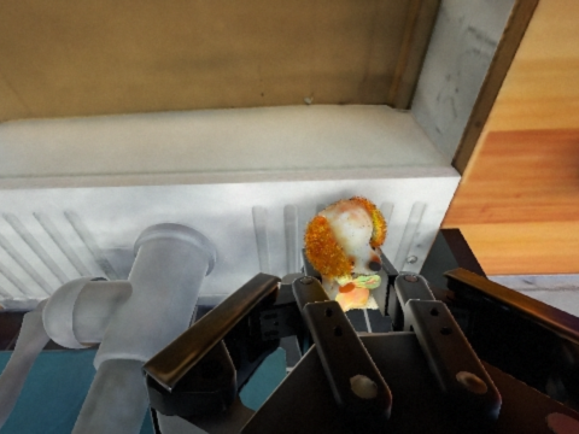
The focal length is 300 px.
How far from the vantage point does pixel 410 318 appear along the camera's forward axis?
0.100 m

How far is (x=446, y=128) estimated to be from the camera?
0.566 ft

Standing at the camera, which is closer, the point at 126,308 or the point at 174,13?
the point at 126,308

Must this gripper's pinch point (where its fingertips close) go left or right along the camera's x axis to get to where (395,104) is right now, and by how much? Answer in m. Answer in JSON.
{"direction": "right", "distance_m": 0.049}

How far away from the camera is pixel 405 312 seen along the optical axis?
0.351ft

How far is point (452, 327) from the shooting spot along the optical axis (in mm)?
89

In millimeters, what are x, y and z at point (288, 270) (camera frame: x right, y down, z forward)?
(-1, 38, 209)

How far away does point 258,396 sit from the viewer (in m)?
0.155

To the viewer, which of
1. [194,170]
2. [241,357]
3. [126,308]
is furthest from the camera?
[194,170]

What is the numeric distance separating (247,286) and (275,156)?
9.1 cm

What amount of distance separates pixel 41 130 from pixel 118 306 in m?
0.162

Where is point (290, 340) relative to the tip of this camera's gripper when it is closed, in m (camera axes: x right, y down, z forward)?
(-0.028, 0.062, 0.040)

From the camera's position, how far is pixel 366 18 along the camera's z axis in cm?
18.8

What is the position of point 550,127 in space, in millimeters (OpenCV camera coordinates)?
(119, -41, 139)

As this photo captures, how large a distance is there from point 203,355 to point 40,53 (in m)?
0.234

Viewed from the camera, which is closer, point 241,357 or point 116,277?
point 241,357

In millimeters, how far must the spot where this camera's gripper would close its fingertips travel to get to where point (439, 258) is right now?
63

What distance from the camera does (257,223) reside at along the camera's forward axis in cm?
17.8

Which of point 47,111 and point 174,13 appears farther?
point 47,111

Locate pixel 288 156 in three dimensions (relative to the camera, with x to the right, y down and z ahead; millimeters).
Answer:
(-1, -36, 178)

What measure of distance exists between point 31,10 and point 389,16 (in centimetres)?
21.9

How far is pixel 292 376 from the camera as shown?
0.080 meters

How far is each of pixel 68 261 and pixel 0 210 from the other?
0.157 feet

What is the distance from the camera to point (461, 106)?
0.158 m

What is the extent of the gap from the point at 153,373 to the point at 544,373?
0.395 feet

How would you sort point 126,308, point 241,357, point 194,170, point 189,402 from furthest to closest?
point 194,170 > point 126,308 > point 241,357 > point 189,402

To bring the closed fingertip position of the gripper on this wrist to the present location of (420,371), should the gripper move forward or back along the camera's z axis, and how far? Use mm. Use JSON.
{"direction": "back", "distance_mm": 91}
